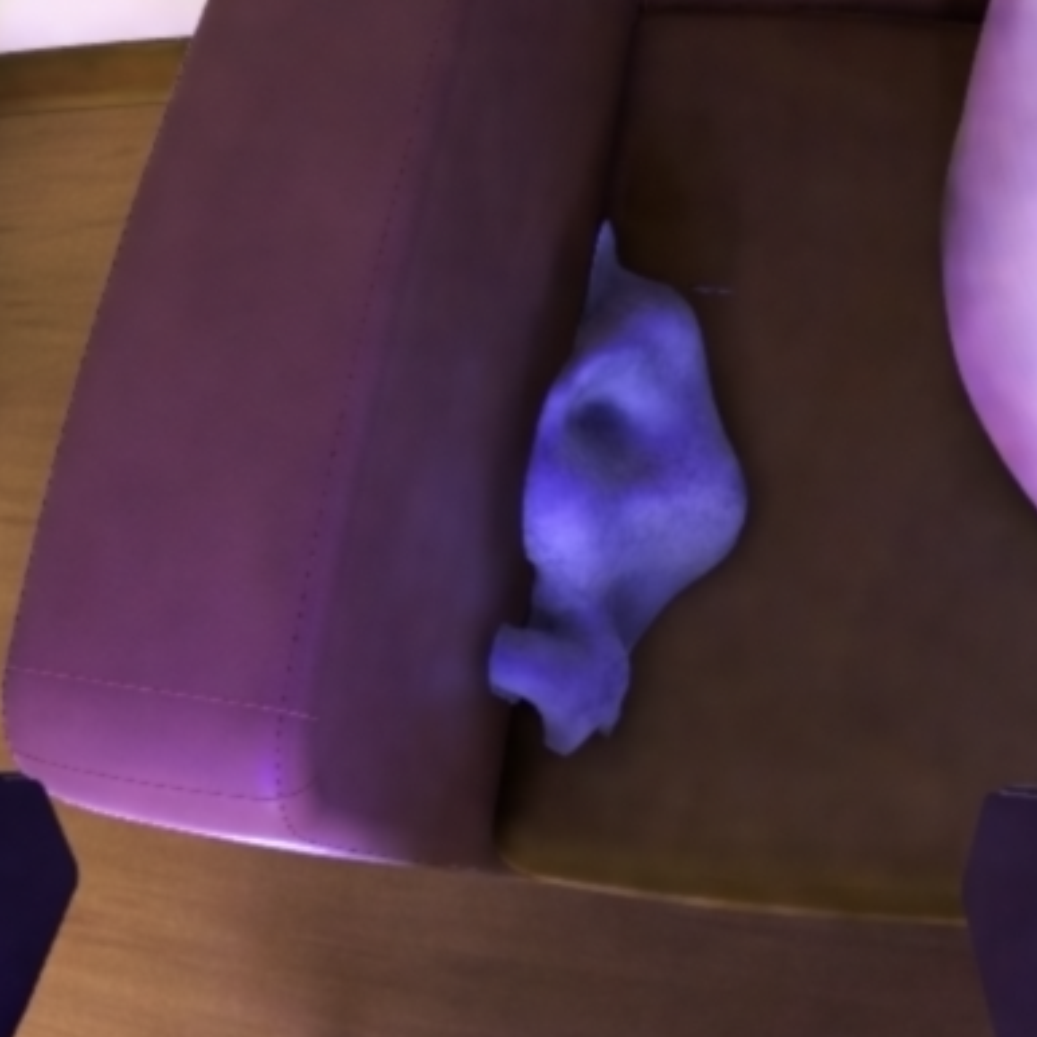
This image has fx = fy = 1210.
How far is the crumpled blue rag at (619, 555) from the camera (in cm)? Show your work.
True span ≈ 19.9 cm
Endpoints: (570, 752), (684, 298)
Apparent span = √((684 - 570)² + (752 - 298)²) = 468 px
Distance from the camera = focal length · true span / apparent span = 1210 · 19.9 / 468 = 51.5 cm
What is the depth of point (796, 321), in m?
0.57
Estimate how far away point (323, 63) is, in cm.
35.1
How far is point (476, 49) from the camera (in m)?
0.37
